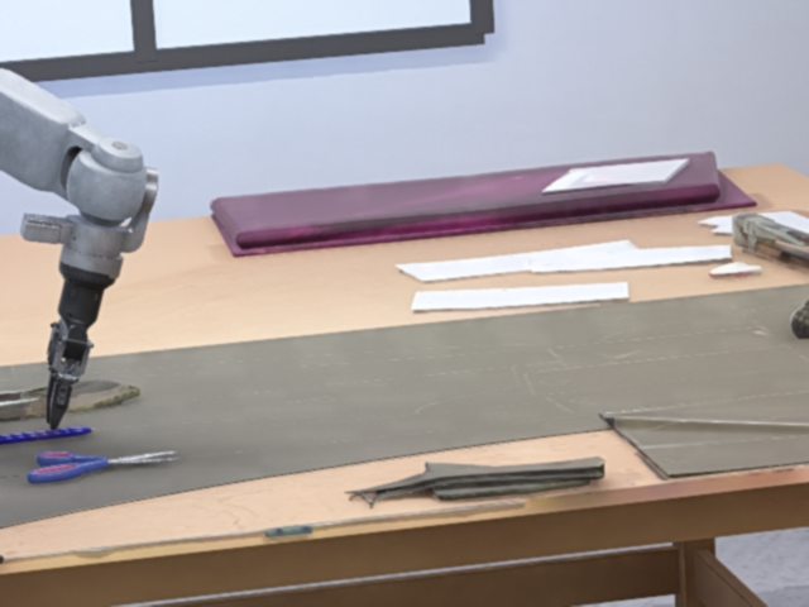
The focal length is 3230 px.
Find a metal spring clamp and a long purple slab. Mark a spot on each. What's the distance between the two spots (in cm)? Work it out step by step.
Metal spring clamp: pixel (103, 390), depth ≈ 405.3 cm
Long purple slab: pixel (350, 204), depth ≈ 513.0 cm
Offset across the image ≈ 39.6 cm
Depth offset = 513.0 − 405.3 = 107.7 cm
Straight-line distance = √(offset across the image² + depth offset²) = √(39.6² + 107.7²) = 114.7 cm
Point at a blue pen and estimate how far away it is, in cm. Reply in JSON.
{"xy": [42, 435], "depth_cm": 388.6}
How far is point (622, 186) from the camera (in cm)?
511.6
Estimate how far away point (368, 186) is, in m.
5.278
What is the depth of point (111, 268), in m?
3.842
